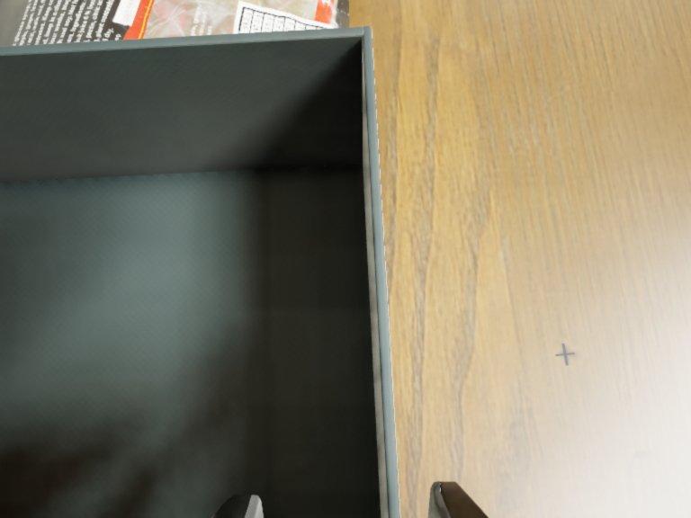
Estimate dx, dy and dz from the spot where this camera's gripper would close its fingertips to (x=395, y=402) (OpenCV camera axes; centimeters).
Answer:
(1.7, 0.6, 9.7)

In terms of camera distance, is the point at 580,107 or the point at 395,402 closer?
the point at 395,402

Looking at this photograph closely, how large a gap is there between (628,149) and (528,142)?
3.6 cm

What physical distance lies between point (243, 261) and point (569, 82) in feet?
0.46

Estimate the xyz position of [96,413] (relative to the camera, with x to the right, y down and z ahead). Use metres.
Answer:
(-0.083, 0.052, 0.190)

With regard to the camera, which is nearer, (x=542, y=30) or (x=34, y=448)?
(x=34, y=448)

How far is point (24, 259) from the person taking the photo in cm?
20.3

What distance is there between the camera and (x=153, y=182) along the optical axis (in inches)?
8.23

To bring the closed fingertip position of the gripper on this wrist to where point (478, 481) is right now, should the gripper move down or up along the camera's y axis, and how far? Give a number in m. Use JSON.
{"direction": "down", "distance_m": 0.030}

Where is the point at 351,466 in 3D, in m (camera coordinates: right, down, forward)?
(0.002, 0.067, 0.183)

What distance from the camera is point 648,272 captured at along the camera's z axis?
198 mm

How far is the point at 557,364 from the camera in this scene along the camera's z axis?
0.19 meters

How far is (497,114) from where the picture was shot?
0.701ft

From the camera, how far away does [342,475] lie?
0.18 meters

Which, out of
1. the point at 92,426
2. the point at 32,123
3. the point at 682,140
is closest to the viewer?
the point at 32,123

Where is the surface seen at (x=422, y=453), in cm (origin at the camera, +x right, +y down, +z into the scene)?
(2.5, 6.4, 18.6)

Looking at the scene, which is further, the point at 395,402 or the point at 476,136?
the point at 476,136

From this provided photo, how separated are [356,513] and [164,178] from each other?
0.13 meters

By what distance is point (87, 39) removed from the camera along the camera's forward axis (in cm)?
20.6

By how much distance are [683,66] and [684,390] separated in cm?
12.1

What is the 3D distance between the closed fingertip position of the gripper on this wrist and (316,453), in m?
0.10

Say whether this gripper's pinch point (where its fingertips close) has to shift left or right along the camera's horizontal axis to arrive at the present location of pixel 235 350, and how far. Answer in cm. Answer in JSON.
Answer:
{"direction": "left", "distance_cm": 3.8}

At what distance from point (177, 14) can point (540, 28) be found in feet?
0.45

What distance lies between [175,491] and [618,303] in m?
0.16

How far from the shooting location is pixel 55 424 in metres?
0.19

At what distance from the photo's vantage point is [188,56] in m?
0.14

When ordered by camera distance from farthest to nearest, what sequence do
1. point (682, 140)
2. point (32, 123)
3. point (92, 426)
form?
point (682, 140), point (92, 426), point (32, 123)
